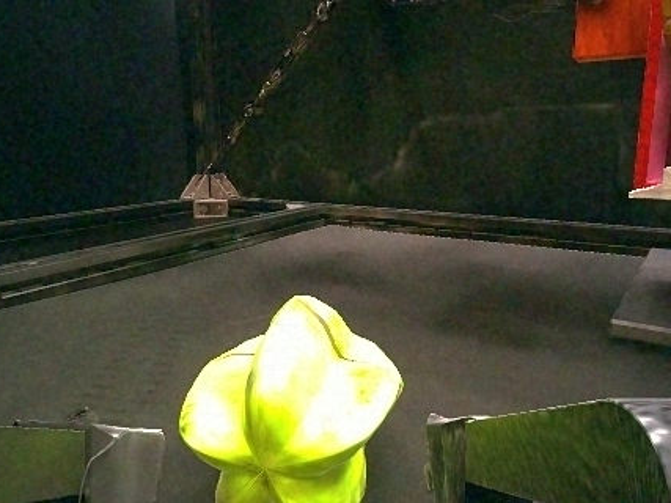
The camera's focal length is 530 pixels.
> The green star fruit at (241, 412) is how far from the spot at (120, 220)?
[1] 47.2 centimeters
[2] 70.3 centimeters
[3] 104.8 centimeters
[1] 47.2 centimeters
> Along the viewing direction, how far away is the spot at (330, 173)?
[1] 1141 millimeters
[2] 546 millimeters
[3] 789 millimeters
[2] 546 millimeters
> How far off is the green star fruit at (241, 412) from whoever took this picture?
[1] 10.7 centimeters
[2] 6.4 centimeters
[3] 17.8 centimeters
[1] 10.7 centimeters
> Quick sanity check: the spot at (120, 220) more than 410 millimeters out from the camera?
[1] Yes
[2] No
[1] Yes
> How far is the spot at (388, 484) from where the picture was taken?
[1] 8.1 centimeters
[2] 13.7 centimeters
[2] 13.7 centimeters
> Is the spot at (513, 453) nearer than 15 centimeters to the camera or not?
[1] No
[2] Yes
[2] Yes
